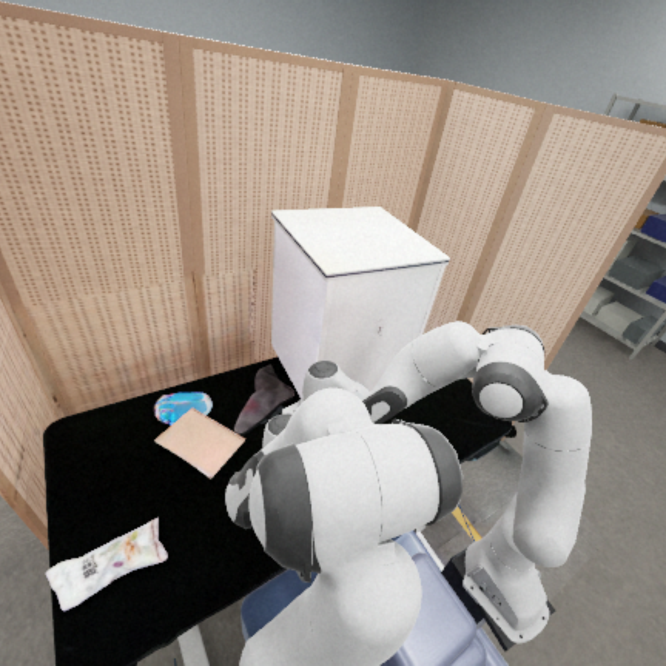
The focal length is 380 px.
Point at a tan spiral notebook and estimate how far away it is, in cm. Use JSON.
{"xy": [187, 433], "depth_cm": 113.5}
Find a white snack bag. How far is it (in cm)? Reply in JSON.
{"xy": [90, 577], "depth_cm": 81.6}
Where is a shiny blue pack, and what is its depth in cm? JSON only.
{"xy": [170, 413], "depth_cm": 117.8}
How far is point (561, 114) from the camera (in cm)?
133.3
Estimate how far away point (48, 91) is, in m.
0.898
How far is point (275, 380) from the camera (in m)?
1.366
